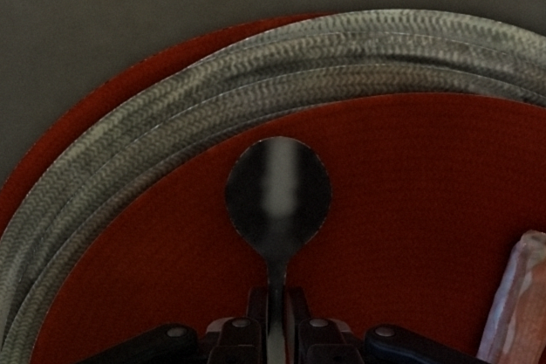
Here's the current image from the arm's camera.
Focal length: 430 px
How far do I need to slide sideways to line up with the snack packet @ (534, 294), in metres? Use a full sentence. Measured left/right from the fingertips, the snack packet @ (534, 294) sits 0.113 m right.
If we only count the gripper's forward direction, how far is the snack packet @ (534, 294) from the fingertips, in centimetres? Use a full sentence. Only counting the approach direction, the snack packet @ (534, 294) is forward of the fingertip plane by 1.5 cm.
